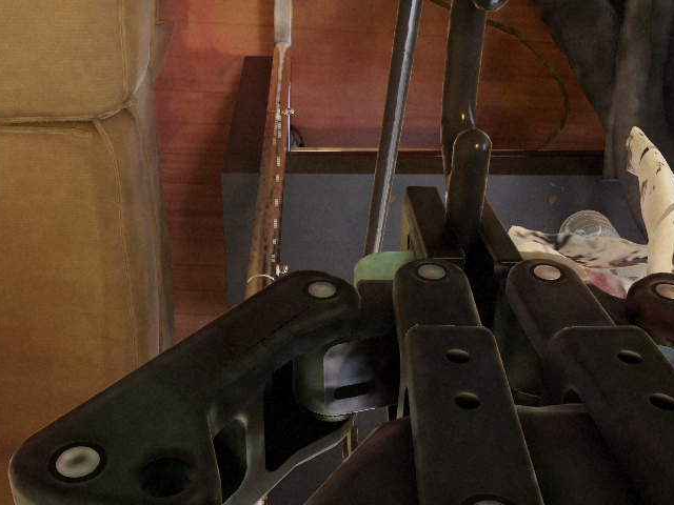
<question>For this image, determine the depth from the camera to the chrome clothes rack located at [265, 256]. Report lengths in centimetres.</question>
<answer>~62.5 cm.</answer>
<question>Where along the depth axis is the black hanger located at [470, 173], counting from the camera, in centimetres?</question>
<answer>~14.0 cm.</answer>
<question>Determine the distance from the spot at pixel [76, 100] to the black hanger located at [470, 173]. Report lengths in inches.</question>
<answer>~30.2 in.</answer>
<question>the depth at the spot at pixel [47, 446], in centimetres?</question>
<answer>~8.8 cm.</answer>
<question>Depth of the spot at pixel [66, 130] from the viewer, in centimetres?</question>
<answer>~84.9 cm.</answer>
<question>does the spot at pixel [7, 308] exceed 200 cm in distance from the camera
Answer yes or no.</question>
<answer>No.</answer>
